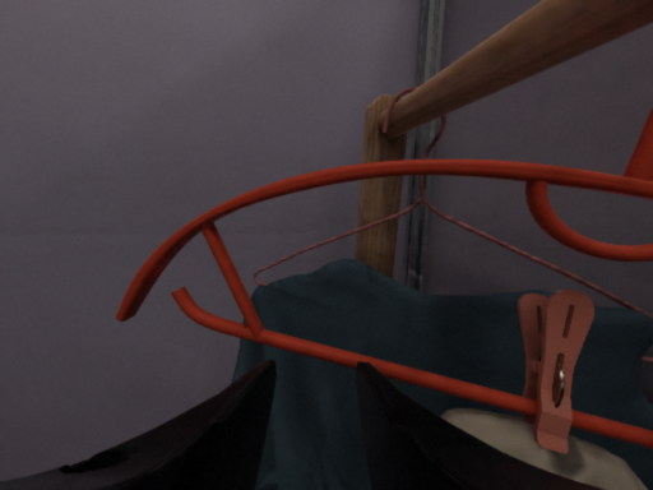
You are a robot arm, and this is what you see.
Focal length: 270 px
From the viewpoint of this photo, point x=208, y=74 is 43.6 centimeters away.
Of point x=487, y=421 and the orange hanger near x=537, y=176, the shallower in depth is the orange hanger near x=537, y=176.
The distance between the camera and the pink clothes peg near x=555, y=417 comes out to 10.6 centimeters.
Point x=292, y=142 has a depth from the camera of 49.2 centimeters.
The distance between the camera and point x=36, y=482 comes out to 3.4 centimeters.
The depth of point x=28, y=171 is 39.2 centimeters.
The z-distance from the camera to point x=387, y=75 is 49.2 centimeters.
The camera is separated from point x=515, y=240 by 34.5 centimeters.
